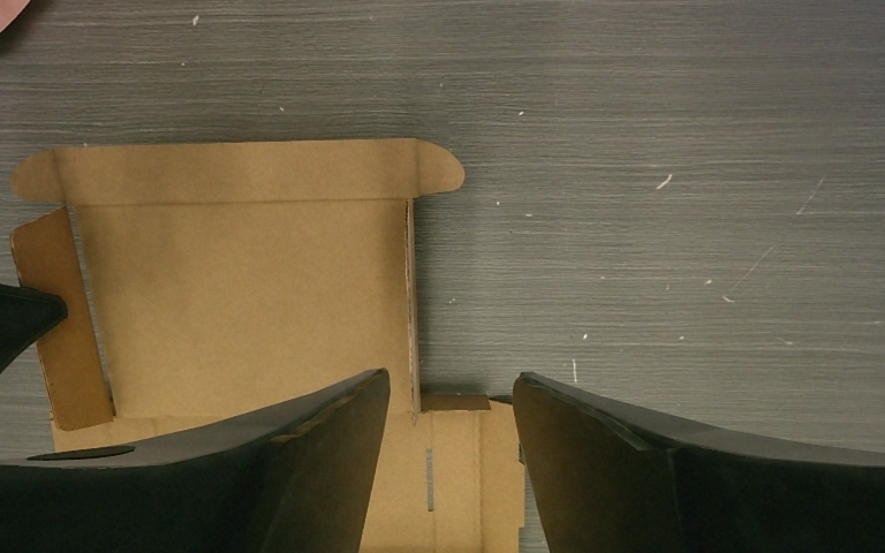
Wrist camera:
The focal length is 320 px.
From the wrist camera, does the point at (x=821, y=225) show up left or right of the gripper? Tell me briefly.
Answer: I'm going with right.
From the wrist camera, does the point at (x=131, y=323) show up left or right of the gripper? Tell me briefly.
Answer: I'm going with left.
From the wrist camera, does the point at (x=43, y=245) show up left or right of the gripper? Tell me briefly.
Answer: I'm going with left.
how far ahead along the gripper direction is the point at (x=131, y=323)
Give it in millimetres. Tell me briefly.
Answer: The point at (x=131, y=323): 72 mm.
Still short of the point at (x=821, y=225) after the jaws advance 200 mm straight ahead?
Answer: No.
I'd like the distance from the camera to the point at (x=43, y=245). Give it in millimetres. Tell me briefly.
Answer: Maybe 159 mm.
